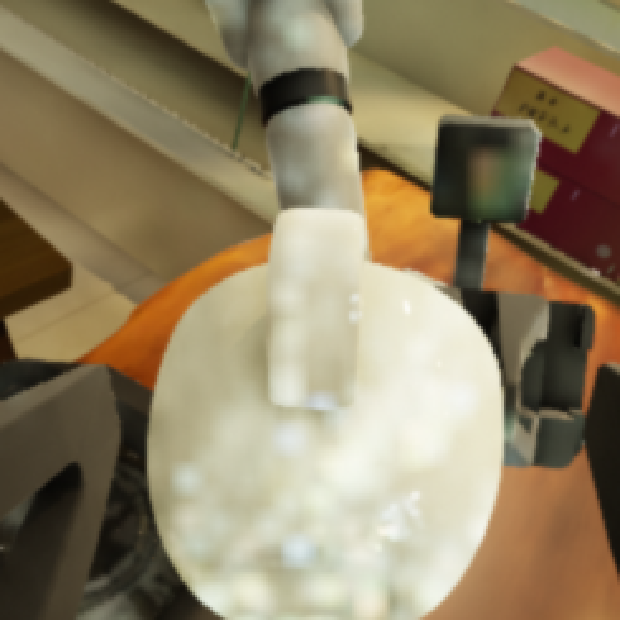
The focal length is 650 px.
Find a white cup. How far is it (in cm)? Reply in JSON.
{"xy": [312, 439], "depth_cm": 13.8}
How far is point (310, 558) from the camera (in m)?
0.14
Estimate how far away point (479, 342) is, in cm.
17.5
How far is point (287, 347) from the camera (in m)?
0.13
